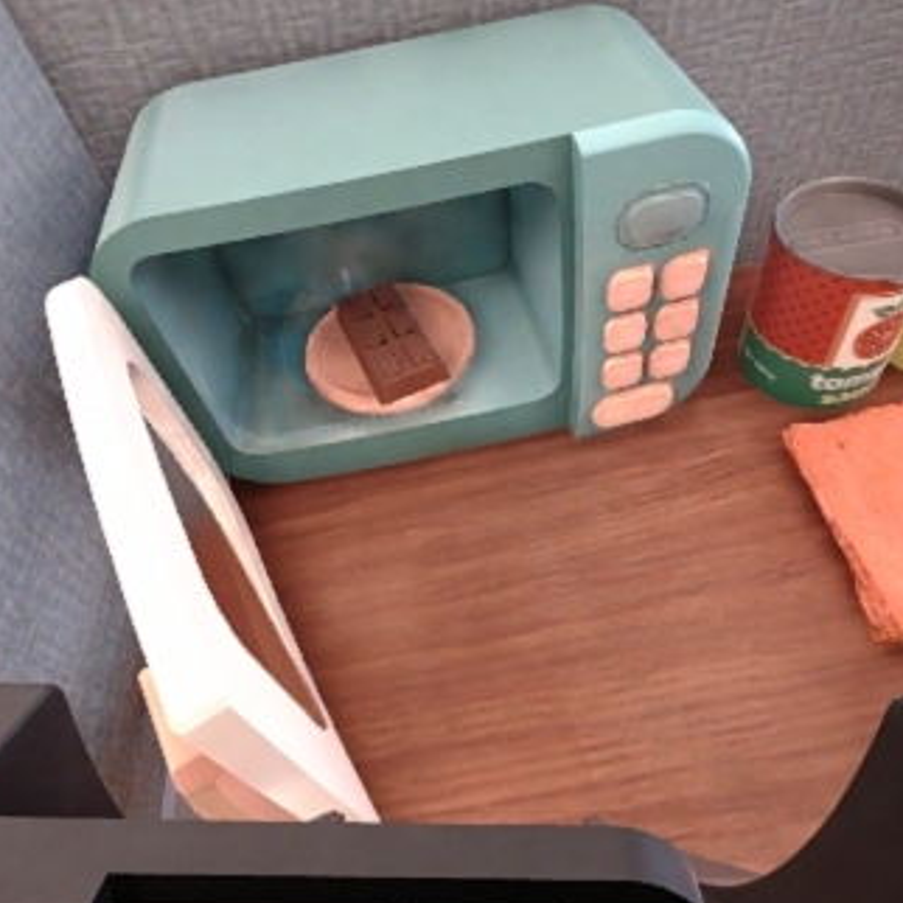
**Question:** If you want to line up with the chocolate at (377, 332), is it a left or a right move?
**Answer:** left

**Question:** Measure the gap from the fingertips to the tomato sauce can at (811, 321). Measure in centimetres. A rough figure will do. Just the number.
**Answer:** 24

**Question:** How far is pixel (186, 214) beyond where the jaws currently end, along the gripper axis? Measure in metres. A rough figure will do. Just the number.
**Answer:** 0.13

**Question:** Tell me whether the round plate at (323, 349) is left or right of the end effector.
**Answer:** left

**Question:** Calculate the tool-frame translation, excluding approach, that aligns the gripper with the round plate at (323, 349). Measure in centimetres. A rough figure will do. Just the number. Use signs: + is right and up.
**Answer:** [-7, 4]

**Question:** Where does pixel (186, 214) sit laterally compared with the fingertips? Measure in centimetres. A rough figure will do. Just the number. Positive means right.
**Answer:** -9

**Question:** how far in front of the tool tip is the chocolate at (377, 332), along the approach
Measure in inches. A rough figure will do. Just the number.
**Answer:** 8

